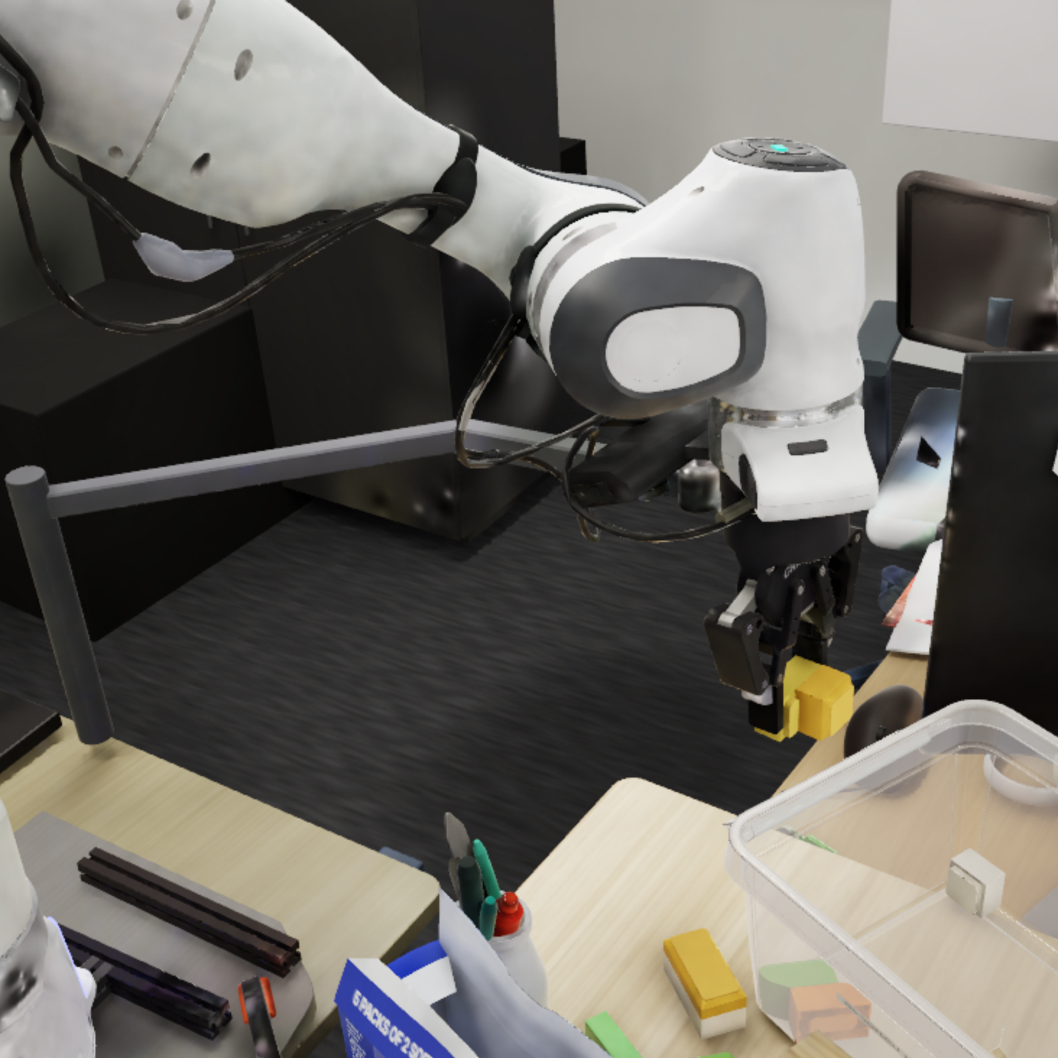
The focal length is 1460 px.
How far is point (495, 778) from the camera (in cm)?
250.8
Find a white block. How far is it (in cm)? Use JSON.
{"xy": [964, 883], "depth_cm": 101.7}
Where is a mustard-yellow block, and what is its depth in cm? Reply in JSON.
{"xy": [700, 973], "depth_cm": 95.8}
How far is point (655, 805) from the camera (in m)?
1.150
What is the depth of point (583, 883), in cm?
108.3
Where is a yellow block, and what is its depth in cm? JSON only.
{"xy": [815, 701], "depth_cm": 89.7}
